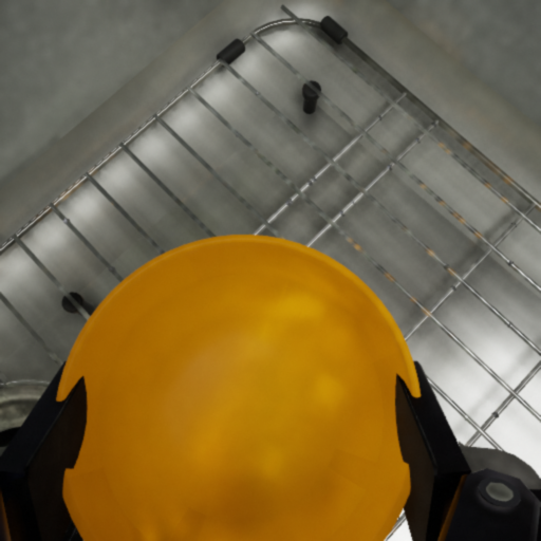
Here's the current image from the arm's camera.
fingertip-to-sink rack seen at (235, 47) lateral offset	left: 0.015m
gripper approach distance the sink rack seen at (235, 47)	0.254m
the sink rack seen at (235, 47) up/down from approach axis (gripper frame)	up: 0.075m
